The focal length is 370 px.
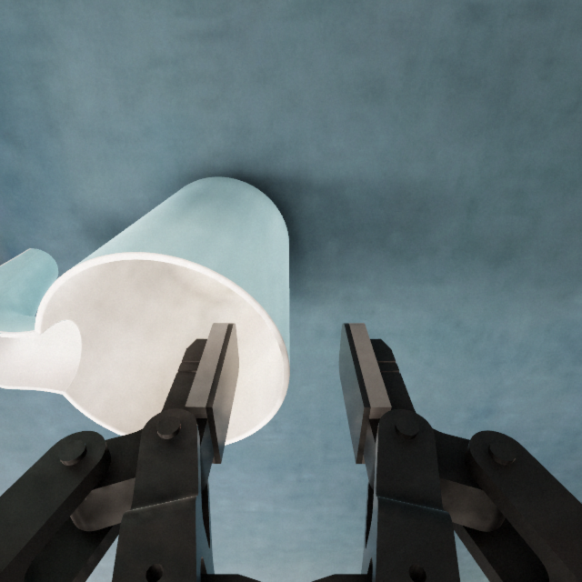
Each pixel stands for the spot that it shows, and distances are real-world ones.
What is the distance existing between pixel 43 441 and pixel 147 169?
25.3cm

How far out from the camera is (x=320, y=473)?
309 millimetres

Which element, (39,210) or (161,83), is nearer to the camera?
(161,83)

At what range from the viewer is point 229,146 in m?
0.180

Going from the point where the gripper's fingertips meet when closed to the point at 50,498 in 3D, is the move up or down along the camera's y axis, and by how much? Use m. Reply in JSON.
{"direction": "down", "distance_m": 0.018}

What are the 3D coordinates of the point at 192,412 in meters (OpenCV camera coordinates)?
(-0.024, 0.029, 0.091)

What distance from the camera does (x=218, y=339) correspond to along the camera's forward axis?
111mm

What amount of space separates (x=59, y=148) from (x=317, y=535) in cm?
37.9

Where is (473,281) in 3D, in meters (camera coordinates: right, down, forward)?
(0.103, -0.005, 0.211)

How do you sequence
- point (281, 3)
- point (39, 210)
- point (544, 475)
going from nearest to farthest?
1. point (544, 475)
2. point (281, 3)
3. point (39, 210)

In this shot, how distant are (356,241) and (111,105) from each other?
135 millimetres

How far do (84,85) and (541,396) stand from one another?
12.68 inches

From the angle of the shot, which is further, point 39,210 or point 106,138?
point 39,210

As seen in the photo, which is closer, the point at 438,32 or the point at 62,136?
the point at 438,32

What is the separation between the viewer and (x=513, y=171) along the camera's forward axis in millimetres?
180

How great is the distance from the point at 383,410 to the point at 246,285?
4.9 centimetres

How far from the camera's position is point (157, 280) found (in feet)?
0.630

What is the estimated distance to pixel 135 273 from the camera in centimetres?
17.3

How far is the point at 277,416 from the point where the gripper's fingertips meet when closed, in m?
0.171

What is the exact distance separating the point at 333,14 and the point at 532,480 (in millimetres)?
171

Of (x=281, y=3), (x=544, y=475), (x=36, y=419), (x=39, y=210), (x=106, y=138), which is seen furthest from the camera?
(x=36, y=419)

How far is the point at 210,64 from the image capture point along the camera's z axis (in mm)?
163

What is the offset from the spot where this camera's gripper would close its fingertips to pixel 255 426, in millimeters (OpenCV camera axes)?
(-12, 27, 9)

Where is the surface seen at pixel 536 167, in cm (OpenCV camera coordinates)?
(11.7, -5.9, 17.8)

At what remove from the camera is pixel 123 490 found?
79mm

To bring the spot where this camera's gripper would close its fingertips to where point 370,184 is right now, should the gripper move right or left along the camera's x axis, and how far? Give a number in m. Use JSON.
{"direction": "right", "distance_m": 0.040}

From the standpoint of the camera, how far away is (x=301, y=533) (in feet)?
1.180
